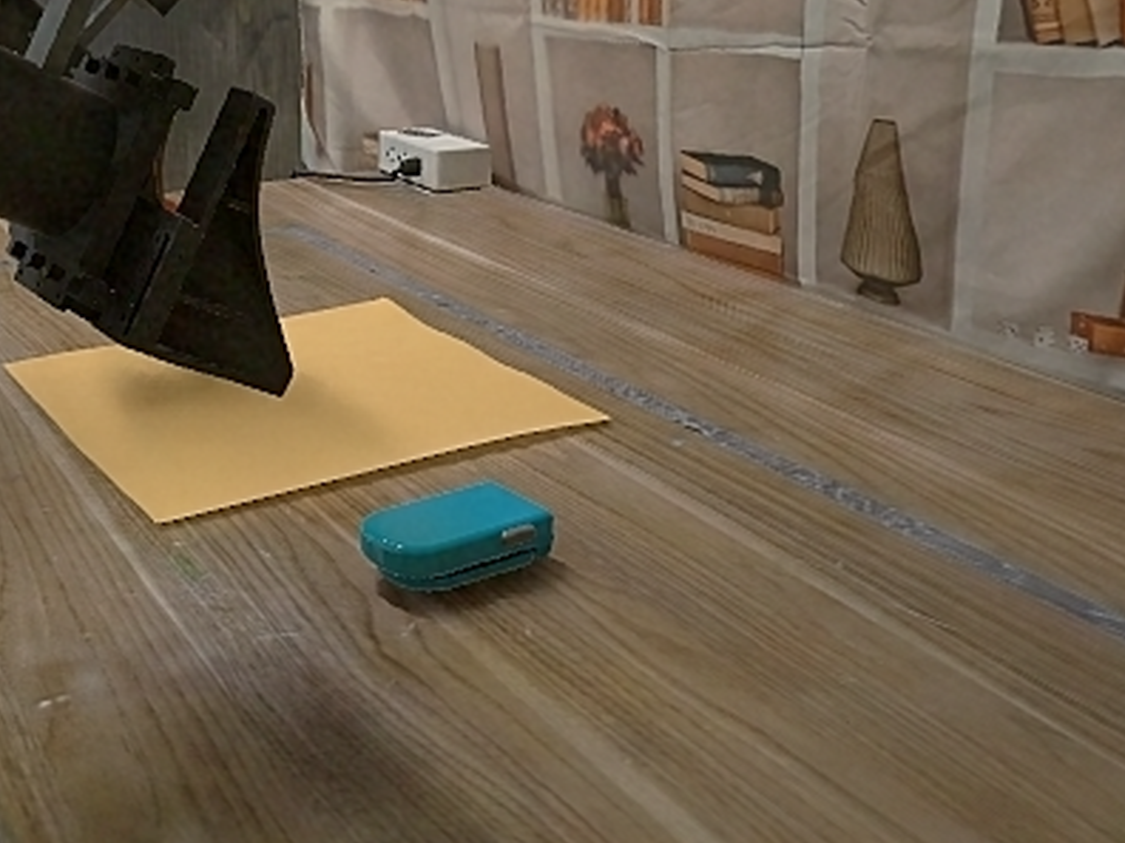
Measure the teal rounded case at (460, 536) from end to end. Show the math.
Physical span: about 9.3 cm
Edges: (369, 561), (551, 513)
Span in the image = sqrt((551 - 369)^2 + (561 - 513)^2) = 188 px
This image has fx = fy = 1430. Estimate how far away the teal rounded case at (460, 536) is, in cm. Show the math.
Distance = focal length * physical span / span in the image = 1430 * 9.3 / 188 = 70.7 cm
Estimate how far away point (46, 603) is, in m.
0.673
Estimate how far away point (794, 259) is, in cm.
115.3
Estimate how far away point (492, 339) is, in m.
1.044
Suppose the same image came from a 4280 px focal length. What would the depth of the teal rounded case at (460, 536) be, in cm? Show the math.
Distance = focal length * physical span / span in the image = 4280 * 9.3 / 188 = 211.7 cm
